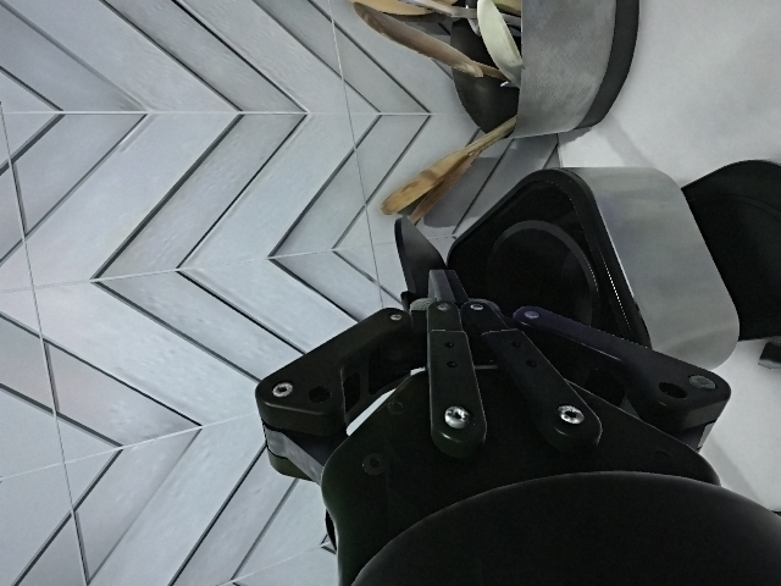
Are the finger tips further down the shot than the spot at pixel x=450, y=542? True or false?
false
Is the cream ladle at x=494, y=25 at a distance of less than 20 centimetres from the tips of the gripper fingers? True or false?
false
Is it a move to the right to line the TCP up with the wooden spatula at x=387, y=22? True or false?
false
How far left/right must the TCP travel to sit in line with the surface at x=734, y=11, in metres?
right by 0.27 metres
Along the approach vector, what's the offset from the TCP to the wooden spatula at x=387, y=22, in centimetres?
17 centimetres
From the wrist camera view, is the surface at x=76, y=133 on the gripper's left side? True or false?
true
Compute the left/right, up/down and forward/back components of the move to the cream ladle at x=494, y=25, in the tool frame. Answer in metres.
right by 0.07 metres, up by 0.15 metres, forward by 0.22 metres
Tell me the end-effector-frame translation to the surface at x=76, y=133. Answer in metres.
left by 0.30 metres, up by 0.06 metres, forward by 0.19 metres
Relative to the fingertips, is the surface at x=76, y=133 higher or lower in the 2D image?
higher
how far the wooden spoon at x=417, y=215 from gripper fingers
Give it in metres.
0.21 metres
